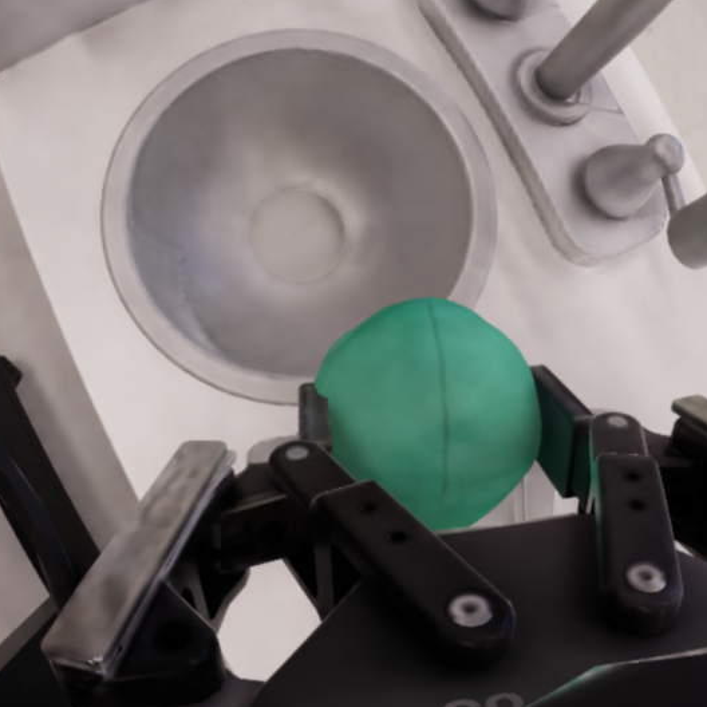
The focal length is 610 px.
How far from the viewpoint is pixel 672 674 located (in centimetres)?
3.7

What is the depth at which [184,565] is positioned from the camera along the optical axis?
0.093m

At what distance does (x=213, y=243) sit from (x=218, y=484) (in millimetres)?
203

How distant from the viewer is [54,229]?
23.1cm

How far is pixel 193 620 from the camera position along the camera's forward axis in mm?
76

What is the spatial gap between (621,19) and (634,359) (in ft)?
0.482

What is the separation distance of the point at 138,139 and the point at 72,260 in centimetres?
5.8

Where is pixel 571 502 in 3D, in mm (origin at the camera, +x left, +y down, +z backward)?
(-94, 64, -248)

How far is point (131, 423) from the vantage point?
23.2 cm

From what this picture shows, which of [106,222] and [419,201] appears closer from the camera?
[106,222]

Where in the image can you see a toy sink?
(256, 244)

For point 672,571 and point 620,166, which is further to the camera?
point 620,166

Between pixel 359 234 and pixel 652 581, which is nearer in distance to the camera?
pixel 652 581

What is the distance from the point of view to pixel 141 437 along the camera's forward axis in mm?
233

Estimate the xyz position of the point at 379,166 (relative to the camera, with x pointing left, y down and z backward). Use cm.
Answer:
(-1.4, -9.2, -29.4)

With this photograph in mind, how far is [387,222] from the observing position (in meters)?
0.300

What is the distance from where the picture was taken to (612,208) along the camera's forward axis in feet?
0.745

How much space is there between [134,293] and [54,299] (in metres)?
0.035
